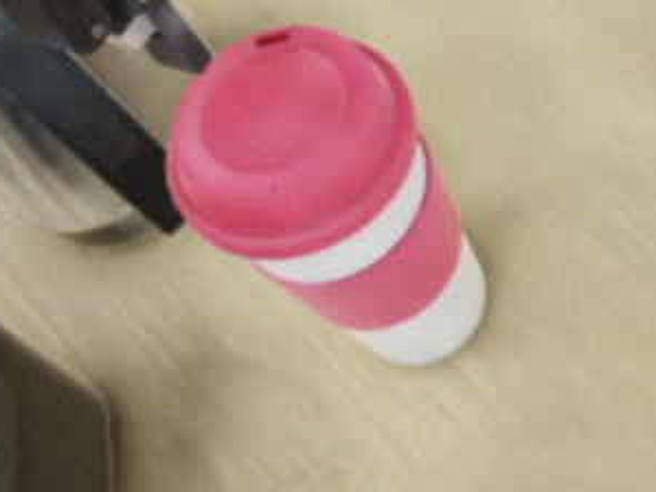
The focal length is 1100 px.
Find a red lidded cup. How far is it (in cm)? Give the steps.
Pixel: (286, 161)
Edges: (169, 142), (416, 142)
Size in pixels = 416 - 169 = 247 px
Physical size ≈ 8.9 cm
Distance from the camera = focal length · physical size / size in pixels = 1100 · 8.9 / 247 = 39.6 cm
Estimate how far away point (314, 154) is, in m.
0.382
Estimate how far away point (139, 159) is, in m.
0.496
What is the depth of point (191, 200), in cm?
40.1
